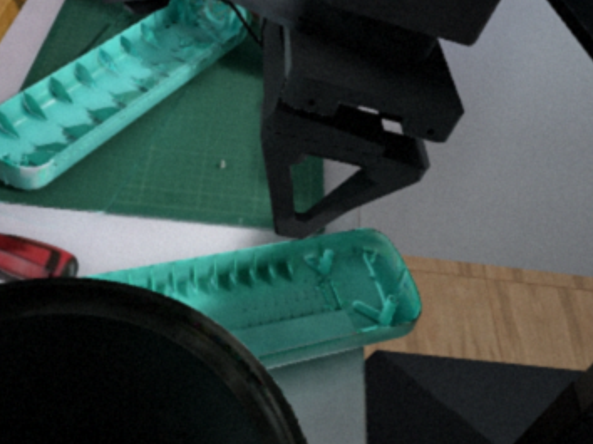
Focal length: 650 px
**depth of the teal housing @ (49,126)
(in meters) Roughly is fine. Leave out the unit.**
0.61

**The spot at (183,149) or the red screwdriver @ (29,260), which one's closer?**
red screwdriver @ (29,260)

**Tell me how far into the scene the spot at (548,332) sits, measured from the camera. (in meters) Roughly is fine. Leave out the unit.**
1.76

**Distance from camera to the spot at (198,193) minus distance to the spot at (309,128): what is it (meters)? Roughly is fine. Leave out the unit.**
0.36

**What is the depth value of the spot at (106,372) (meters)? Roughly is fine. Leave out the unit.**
0.31

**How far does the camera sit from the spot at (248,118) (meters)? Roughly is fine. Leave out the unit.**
0.66

